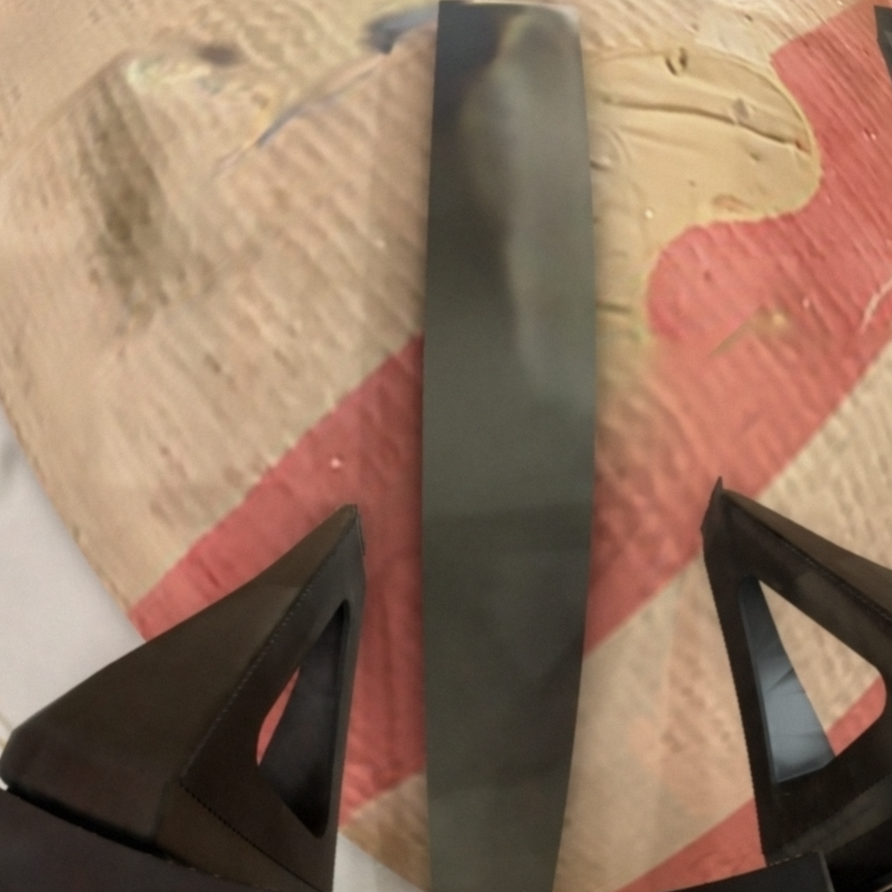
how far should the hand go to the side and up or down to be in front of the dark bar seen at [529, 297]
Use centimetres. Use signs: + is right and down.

(-0.3, -3.8)

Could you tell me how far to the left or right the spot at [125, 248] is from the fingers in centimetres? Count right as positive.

-10.6

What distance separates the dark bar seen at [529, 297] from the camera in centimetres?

10.1

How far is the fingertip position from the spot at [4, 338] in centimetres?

16.2

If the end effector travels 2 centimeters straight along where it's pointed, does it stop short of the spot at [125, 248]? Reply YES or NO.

YES

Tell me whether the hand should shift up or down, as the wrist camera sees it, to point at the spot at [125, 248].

up

